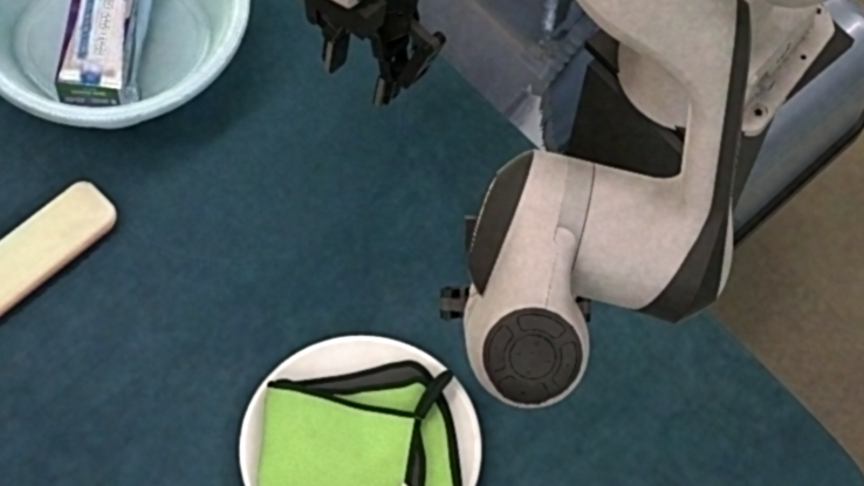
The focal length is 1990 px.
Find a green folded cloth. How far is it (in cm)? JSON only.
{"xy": [327, 451], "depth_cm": 166.8}
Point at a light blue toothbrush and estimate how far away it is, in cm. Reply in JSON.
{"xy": [141, 25], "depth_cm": 183.6}
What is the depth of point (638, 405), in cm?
175.0
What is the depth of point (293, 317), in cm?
175.5
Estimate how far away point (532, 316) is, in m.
1.356
